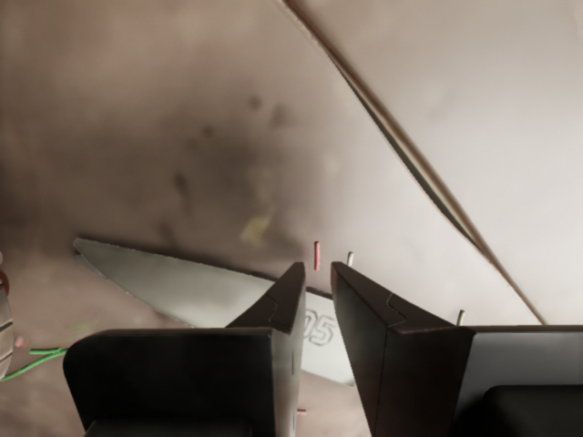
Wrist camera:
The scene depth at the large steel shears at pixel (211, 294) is 115 mm.
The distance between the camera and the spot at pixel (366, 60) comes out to 90 mm.
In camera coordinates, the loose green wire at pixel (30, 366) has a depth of 130 mm.
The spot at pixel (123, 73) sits 92 mm from the camera.
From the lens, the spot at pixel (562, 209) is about 110 mm away.
